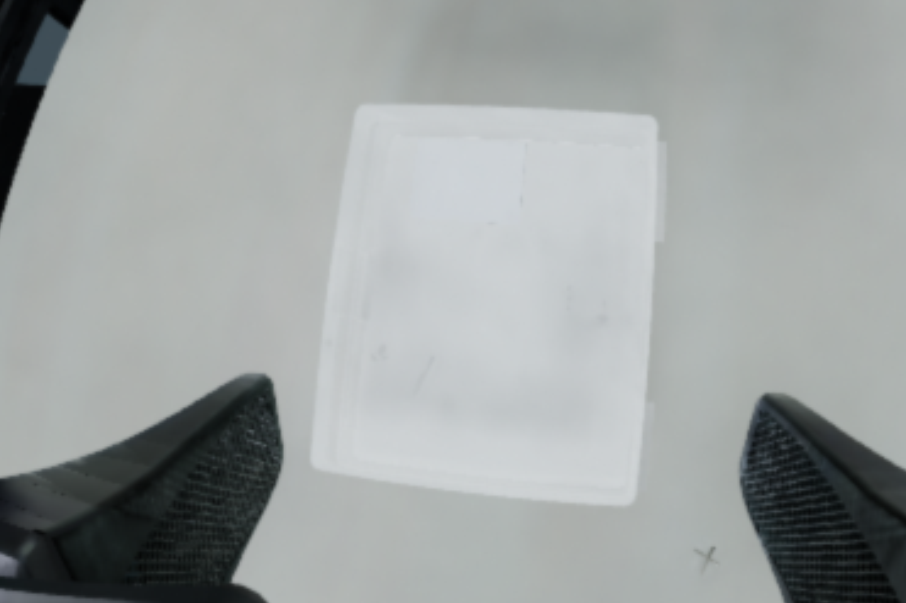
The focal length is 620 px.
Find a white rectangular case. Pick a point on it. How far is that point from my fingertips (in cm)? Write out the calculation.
Where the fingertips would meet: pixel (514, 428), depth ~ 12.0 cm
White rectangular case: pixel (543, 323), depth ~ 16.2 cm
Ahead = object depth - fingertip depth = 16.2 - 12.0 = 4.2 cm
Right of the fingertips ~ 0.8 cm
Down from the fingertips ~ -1.7 cm
Total distance = sqrt(ahead**2 + right**2 + down**2) = sqrt(4.2**2 + 0.8**2 + (-1.7)**2) = 4.6 cm
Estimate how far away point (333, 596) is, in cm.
17.8
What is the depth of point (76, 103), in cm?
22.5
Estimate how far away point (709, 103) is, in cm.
19.7
